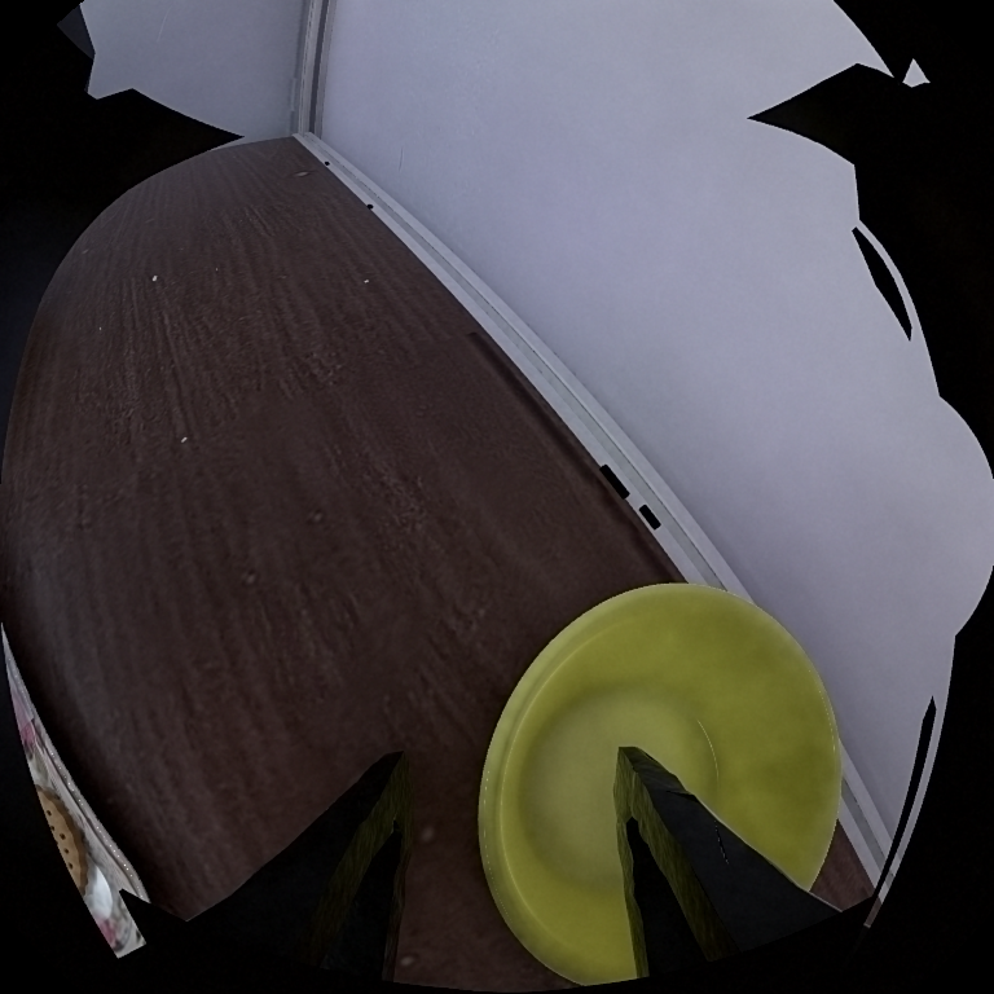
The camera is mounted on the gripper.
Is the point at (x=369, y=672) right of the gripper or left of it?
Left, that's it.
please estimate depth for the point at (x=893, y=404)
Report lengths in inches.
4.6 inches from the camera.
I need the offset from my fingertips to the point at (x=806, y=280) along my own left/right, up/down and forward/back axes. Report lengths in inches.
4.5 inches right, 4.8 inches up and 3.5 inches forward in the gripper frame.
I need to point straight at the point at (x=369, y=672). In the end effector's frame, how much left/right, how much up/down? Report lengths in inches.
To center the point at (x=369, y=672) on the tool axis, the gripper moves 1.8 inches left and 0.5 inches down.
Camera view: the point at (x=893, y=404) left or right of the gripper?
Right, as far as I can tell.
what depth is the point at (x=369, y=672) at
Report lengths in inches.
Roughly 5.2 inches from the viewpoint.
